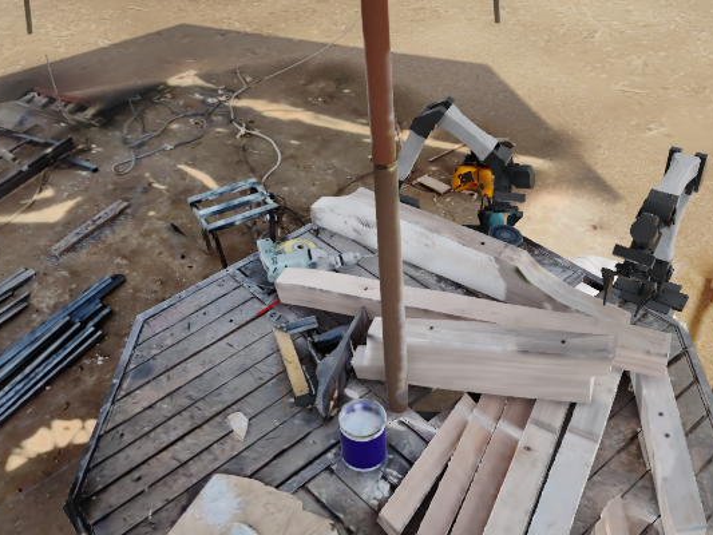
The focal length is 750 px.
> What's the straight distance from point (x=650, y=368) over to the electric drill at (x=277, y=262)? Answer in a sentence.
The direct distance between point (x=650, y=368) and the electric drill at (x=277, y=262) works out to 108 cm.
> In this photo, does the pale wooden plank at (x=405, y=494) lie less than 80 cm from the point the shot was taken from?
no
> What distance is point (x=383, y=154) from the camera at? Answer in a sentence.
The camera sees point (x=383, y=154) at a depth of 144 cm.
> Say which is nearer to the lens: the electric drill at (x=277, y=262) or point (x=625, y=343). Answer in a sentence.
Comparing the electric drill at (x=277, y=262) with point (x=625, y=343), the nearer to the camera is point (x=625, y=343).
